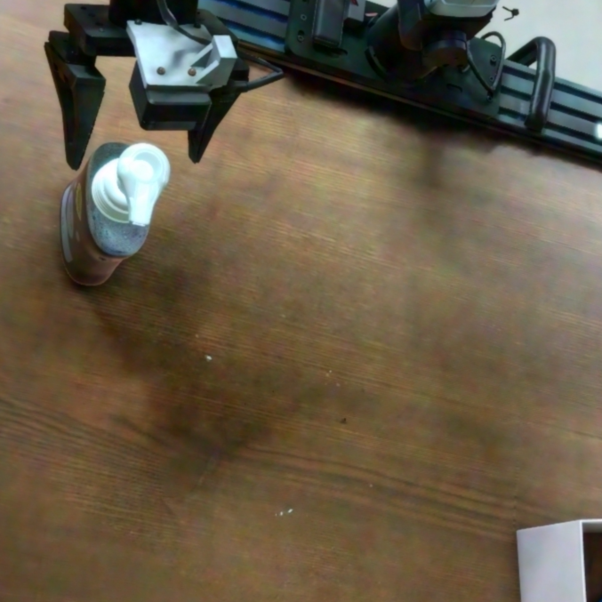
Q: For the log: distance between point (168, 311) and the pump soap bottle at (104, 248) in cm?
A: About 12.4cm apart.
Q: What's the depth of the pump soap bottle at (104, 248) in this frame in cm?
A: Maybe 95.1cm.
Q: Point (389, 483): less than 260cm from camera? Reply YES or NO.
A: YES
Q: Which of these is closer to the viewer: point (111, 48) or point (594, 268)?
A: It's point (111, 48).
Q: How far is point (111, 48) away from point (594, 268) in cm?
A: About 54.3cm apart.
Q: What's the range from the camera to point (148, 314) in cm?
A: Depth: 105.5cm.
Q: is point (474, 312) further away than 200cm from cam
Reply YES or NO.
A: NO
